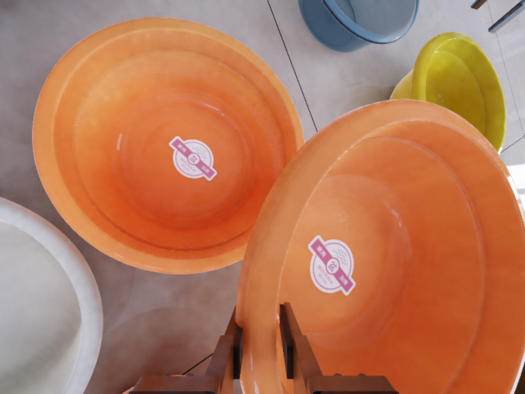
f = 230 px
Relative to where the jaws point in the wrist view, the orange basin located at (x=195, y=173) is 4.9 inches up.
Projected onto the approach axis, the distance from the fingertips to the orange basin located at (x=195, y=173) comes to 8.6 inches.
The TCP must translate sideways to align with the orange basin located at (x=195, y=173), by 4.4 inches to the left.
